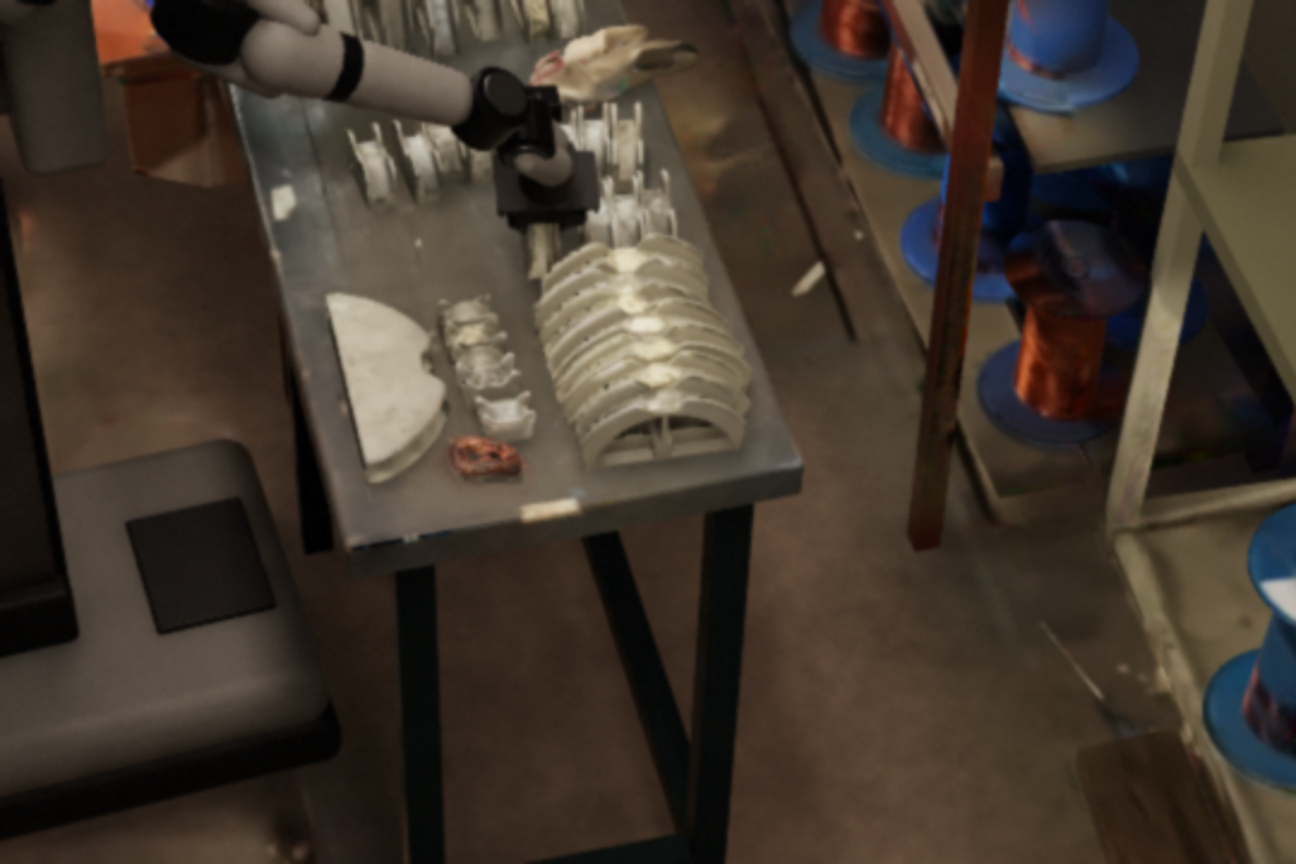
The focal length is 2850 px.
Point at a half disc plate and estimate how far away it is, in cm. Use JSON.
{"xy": [387, 445], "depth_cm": 270.4}
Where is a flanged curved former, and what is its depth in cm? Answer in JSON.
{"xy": [622, 344], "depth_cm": 276.5}
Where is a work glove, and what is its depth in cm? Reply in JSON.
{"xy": [591, 63], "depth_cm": 314.1}
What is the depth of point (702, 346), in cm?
276.4
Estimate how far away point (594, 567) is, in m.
3.60
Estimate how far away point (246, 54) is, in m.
2.54
